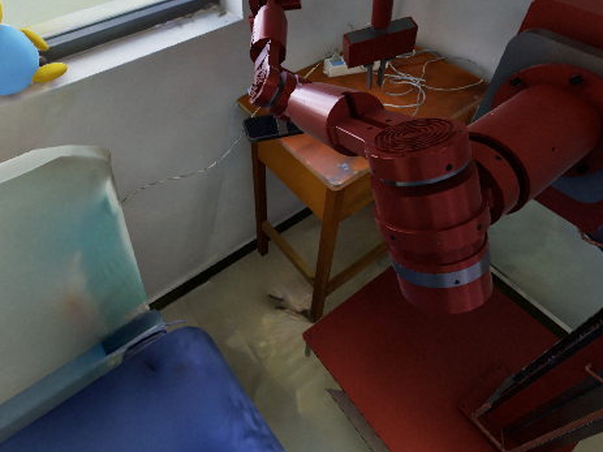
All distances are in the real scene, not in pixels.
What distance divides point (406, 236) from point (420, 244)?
1.0 cm

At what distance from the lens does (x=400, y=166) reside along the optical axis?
0.292 meters

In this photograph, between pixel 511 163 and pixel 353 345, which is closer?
pixel 511 163

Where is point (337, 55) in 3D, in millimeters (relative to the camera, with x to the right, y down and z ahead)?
(96, -497, 1099)

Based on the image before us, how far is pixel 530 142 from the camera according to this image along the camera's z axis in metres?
0.347

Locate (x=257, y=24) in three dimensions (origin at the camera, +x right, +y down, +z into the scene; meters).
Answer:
(-0.077, -0.341, 0.616)

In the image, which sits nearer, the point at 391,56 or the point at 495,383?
the point at 391,56

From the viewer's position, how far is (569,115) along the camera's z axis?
37.0 cm

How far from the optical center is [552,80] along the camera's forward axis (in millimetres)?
392

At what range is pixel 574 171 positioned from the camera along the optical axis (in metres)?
0.431

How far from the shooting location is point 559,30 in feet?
1.331

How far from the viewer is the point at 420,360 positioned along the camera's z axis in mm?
1205

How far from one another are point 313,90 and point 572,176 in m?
0.274

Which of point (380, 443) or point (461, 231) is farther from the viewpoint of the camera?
point (380, 443)

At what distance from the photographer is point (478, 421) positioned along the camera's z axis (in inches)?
42.73

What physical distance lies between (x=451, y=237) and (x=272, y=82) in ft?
1.131

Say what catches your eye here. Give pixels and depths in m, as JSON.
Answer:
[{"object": "toy duck", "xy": [7, 67], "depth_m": 0.620}]

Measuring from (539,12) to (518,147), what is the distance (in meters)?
0.178
